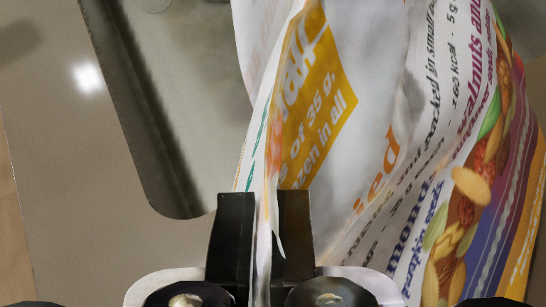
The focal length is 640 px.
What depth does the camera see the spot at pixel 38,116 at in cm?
roughly 54.7 cm
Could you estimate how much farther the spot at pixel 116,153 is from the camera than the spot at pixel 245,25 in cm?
roughly 30.0 cm
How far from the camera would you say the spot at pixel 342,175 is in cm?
roughly 15.0 cm
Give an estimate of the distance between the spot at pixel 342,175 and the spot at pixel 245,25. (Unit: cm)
roughly 7.8 cm
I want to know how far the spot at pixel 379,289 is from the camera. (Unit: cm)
roughly 9.3 cm
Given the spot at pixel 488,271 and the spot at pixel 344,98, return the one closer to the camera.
the spot at pixel 344,98
